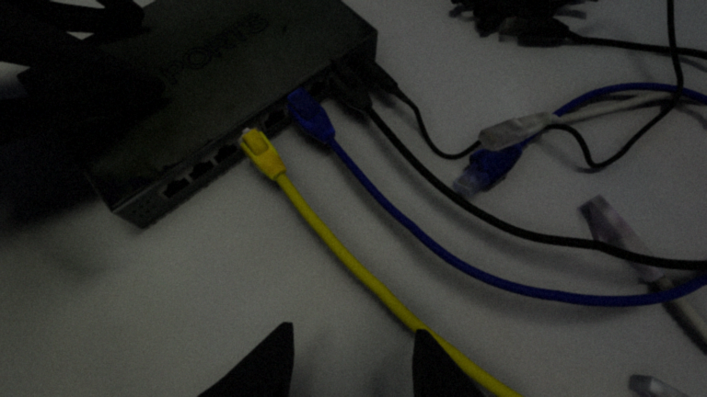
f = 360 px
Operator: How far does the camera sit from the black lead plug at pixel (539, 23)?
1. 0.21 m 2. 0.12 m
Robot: 1
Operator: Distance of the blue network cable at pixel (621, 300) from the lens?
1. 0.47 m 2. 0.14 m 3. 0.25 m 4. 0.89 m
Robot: 2
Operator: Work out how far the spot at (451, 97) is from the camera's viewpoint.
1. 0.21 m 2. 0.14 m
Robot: 1
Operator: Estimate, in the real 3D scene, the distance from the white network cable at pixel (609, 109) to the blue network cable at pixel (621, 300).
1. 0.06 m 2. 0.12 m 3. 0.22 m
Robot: 2
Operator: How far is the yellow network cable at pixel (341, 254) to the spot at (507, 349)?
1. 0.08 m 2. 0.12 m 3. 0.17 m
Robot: 1
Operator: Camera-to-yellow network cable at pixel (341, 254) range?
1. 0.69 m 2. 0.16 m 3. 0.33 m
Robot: 2
